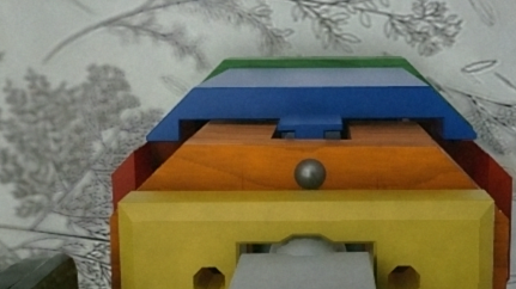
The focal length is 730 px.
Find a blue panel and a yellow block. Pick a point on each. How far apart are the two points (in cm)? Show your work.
Blue panel: pixel (363, 92), depth: about 15.9 cm
Yellow block: pixel (431, 221), depth: about 12.6 cm
Difference across the image: about 2.5 cm
Depth difference = 15.9 - 12.6 = 3.3 cm
Total distance = sqrt(difference across the image^2 + depth difference^2) = sqrt(2.5^2 + 3.3^2) = 4.1 cm
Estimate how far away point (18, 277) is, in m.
0.11
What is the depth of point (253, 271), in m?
0.12
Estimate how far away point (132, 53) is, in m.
0.23
